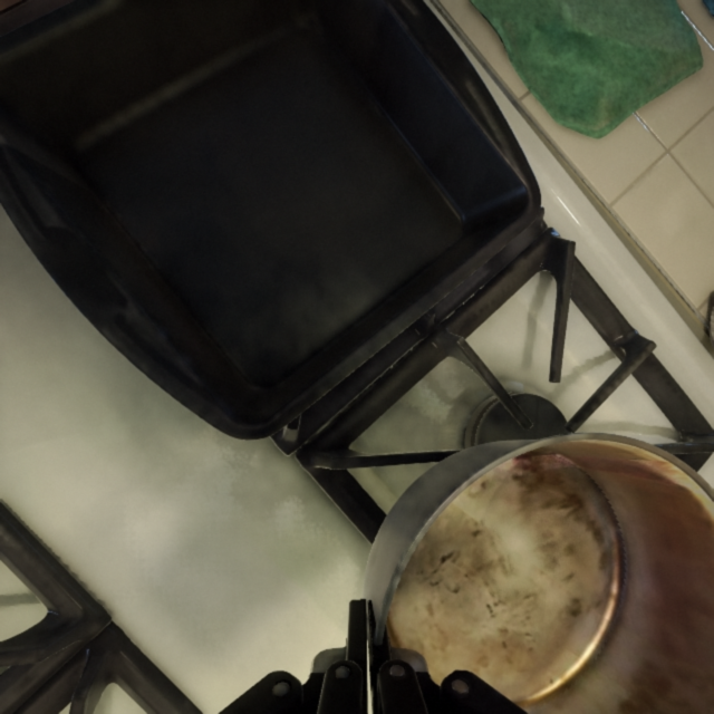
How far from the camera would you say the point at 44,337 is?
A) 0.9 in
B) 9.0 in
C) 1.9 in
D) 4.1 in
B
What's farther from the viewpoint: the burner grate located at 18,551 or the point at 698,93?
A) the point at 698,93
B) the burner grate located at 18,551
A
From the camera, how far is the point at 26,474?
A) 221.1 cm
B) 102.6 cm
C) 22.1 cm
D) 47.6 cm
C
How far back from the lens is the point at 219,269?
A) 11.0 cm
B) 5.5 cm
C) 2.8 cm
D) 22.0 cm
D
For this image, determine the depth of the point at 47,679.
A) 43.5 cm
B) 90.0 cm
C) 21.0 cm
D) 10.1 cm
C
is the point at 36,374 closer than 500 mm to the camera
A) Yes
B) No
A
